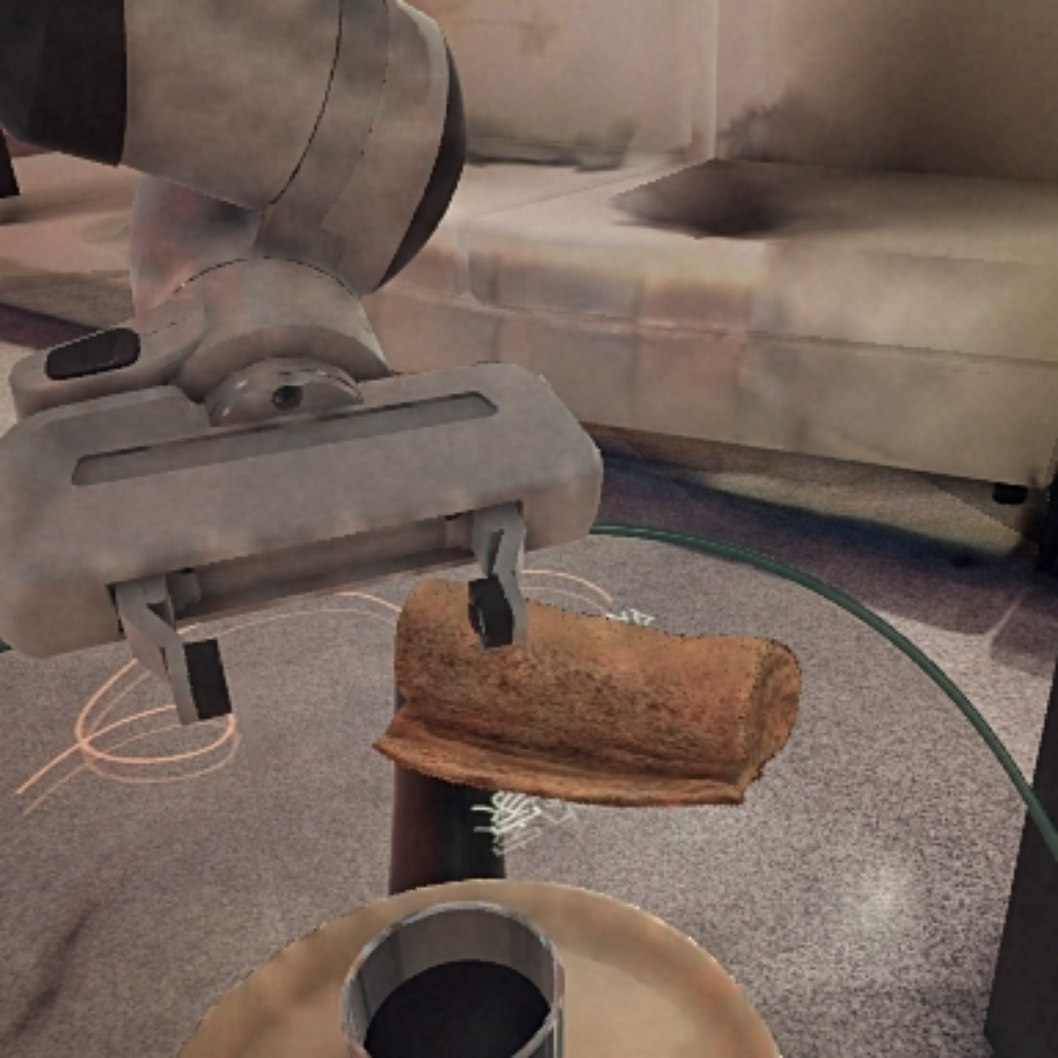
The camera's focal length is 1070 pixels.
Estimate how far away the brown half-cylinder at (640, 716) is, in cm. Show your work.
Physical span ≈ 18.7 cm
Edge pixels: (394, 671), (784, 743)
Span in the image = √((784 − 394)² + (743 − 671)²) = 397 px
Depth = focal length × physical span ÷ span in the image = 1070 × 18.7 ÷ 397 = 50.4 cm
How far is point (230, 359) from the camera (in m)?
0.37
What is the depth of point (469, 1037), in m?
0.31
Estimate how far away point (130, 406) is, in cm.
35.8
